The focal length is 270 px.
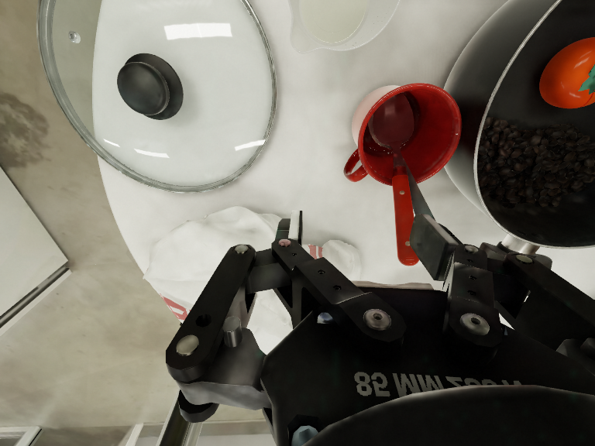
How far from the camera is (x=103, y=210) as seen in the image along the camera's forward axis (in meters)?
1.219

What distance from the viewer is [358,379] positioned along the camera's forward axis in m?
0.064

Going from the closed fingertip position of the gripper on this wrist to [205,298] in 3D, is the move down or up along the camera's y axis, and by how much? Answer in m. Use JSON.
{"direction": "down", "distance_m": 0.026}

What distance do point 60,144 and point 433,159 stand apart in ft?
4.507

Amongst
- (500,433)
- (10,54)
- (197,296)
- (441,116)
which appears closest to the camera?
(500,433)

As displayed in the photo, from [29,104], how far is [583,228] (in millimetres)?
1551

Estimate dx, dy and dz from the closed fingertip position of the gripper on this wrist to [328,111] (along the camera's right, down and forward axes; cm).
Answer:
(-0.1, -12.7, 13.6)

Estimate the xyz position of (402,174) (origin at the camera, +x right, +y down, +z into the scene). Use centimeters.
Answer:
(9.8, -4.5, 24.9)

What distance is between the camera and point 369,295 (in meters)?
0.079

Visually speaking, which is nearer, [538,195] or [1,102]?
[538,195]

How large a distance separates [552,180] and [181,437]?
21.88 inches

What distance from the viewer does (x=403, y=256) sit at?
21.3 centimetres

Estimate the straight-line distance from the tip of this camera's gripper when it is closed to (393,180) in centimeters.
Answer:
10.4

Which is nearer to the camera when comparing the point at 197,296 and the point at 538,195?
the point at 538,195

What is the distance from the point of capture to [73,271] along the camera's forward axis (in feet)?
4.633

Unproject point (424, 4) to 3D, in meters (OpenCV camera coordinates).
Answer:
(0.122, -0.209, 0.255)

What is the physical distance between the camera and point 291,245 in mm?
118

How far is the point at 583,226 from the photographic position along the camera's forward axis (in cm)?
28.3

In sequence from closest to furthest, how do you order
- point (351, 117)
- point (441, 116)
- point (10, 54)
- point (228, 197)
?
point (441, 116) → point (351, 117) → point (228, 197) → point (10, 54)

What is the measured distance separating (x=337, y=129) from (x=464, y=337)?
0.936 ft

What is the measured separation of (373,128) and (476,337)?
0.258m

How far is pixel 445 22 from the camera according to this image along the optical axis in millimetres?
262

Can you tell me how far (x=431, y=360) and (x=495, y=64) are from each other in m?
0.233

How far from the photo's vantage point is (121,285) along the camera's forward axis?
57.25 inches

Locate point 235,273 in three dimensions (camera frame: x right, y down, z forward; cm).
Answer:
(-2.3, 1.9, 10.0)

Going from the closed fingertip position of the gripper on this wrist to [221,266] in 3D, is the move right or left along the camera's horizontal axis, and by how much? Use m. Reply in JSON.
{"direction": "left", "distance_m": 0.066}

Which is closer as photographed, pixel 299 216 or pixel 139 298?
pixel 299 216
